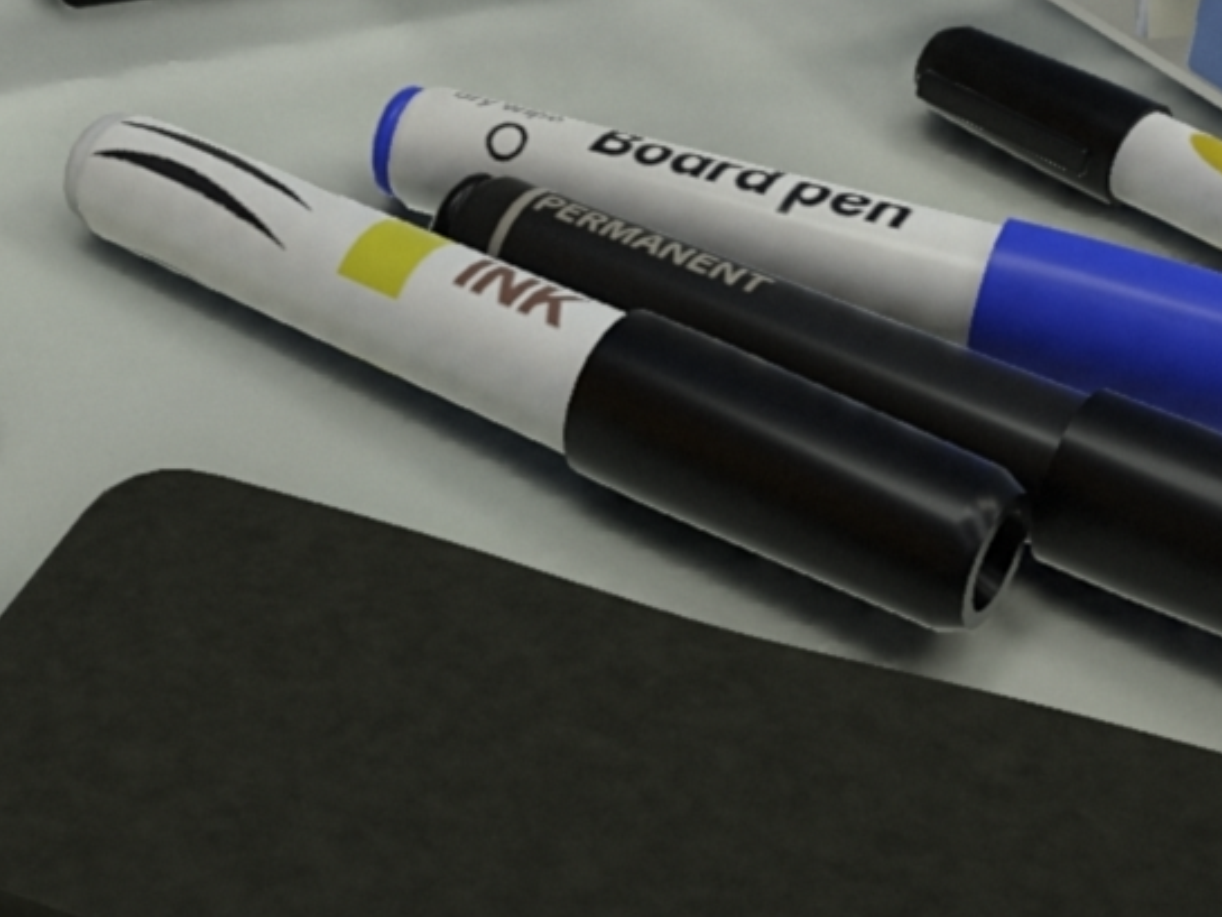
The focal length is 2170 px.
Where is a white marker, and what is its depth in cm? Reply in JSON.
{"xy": [373, 301], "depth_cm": 26.5}
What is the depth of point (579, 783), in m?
0.190
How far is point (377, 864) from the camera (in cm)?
18.2
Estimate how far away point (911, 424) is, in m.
0.245
